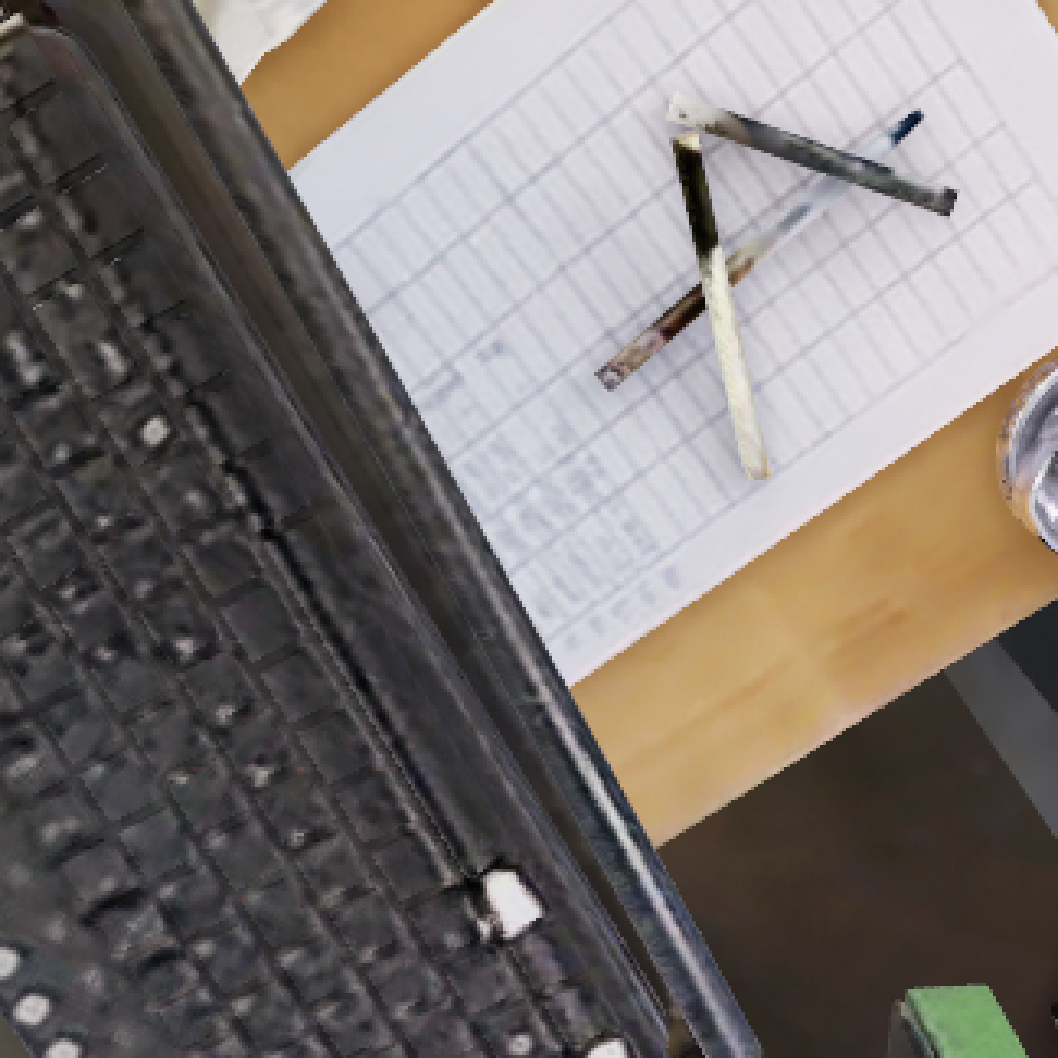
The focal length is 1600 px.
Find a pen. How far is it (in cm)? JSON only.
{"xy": [834, 161], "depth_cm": 53.3}
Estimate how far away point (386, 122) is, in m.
0.56
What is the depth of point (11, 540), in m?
0.40
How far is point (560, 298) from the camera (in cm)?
57.0
